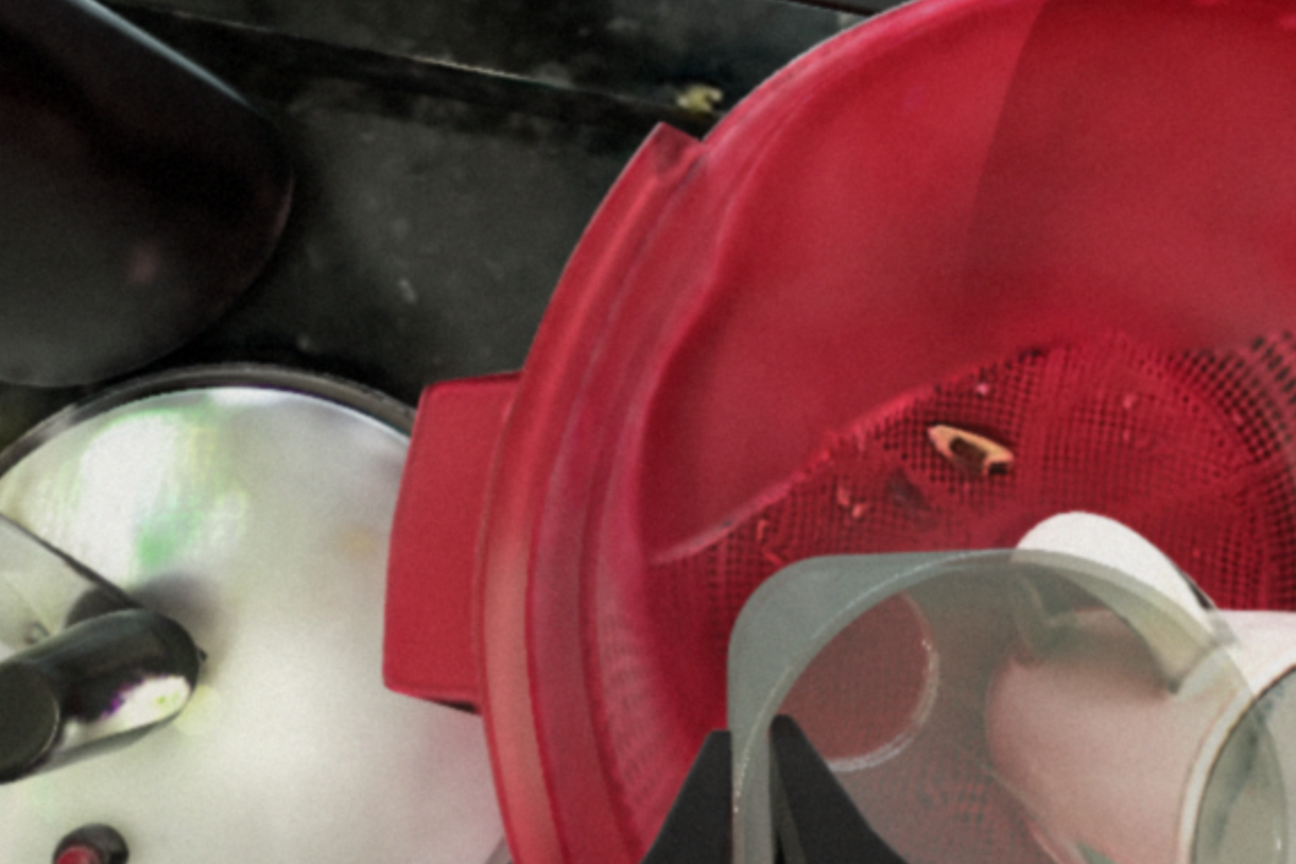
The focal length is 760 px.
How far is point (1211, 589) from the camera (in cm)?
22.4
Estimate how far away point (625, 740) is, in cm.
14.7
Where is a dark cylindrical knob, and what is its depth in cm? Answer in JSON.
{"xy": [87, 711], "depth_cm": 14.8}
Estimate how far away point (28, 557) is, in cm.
17.6
